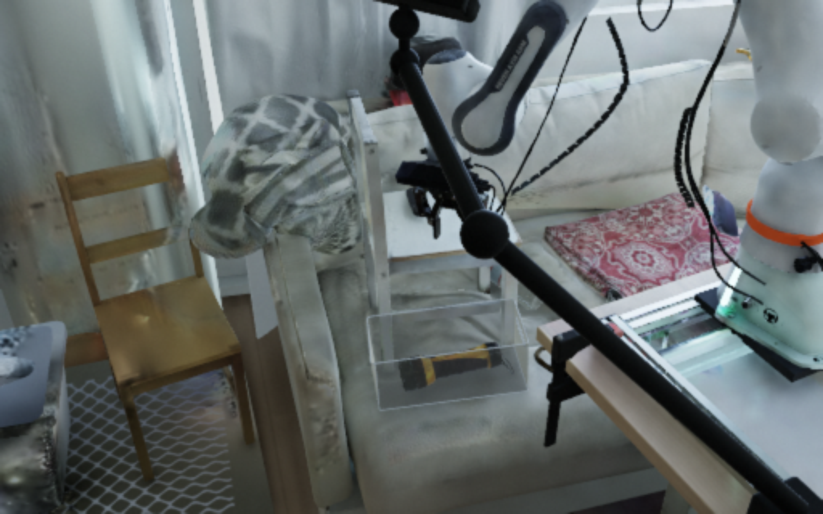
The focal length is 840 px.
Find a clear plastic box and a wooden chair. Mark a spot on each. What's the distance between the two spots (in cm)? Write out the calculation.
Clear plastic box: at (500, 362), depth ≈ 159.9 cm
Wooden chair: at (143, 333), depth ≈ 197.2 cm
Offset across the image ≈ 79.6 cm
Depth offset = 197.2 − 159.9 = 37.3 cm
Straight-line distance = √(offset across the image² + depth offset²) = √(79.6² + 37.3²) = 87.9 cm
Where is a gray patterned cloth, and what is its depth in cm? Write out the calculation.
Pixel: (298, 188)
Opposite edges: (287, 170), (306, 206)
Size in the image = √((306 − 287)² + (206 − 170)²) = 41 px
Actual size ≈ 9.2 cm
Depth = focal length × actual size ÷ size in the image = 840 × 9.2 ÷ 41 = 188.5 cm
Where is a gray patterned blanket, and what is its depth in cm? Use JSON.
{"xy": [269, 116], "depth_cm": 190.6}
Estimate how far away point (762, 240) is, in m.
1.209
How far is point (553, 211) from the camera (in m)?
2.343
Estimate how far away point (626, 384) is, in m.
1.228
